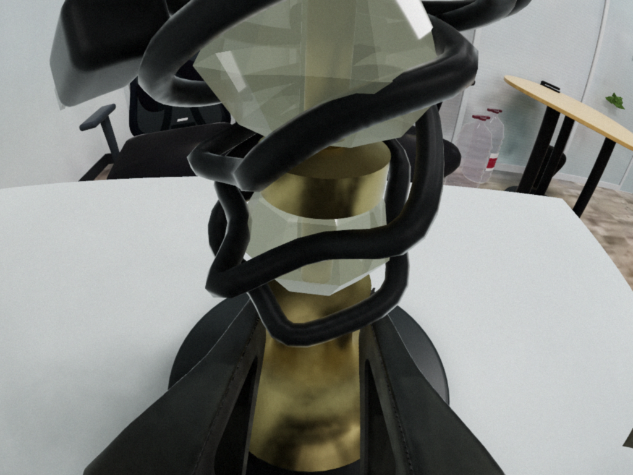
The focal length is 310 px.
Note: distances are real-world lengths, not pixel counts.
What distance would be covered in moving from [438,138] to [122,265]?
0.744 feet

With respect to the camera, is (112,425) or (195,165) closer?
(195,165)

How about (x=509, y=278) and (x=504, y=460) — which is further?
(x=509, y=278)

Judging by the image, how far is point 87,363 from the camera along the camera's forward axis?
139mm

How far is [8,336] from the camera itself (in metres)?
0.14

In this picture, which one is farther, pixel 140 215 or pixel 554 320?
pixel 140 215

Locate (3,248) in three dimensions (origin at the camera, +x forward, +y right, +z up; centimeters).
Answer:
(20.1, -31.6, -1.2)

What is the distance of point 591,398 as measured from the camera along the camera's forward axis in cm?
12.5

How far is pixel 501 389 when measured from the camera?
14.1 centimetres

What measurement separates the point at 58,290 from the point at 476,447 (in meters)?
0.26

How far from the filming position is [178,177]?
0.29 m

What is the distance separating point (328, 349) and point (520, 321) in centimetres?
16.5

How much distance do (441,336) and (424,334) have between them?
3.1 centimetres

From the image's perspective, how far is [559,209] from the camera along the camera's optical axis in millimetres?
286

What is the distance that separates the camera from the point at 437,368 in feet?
0.43

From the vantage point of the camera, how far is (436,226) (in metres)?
0.25

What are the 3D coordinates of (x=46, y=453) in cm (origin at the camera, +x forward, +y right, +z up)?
(9.2, -14.5, -11.5)
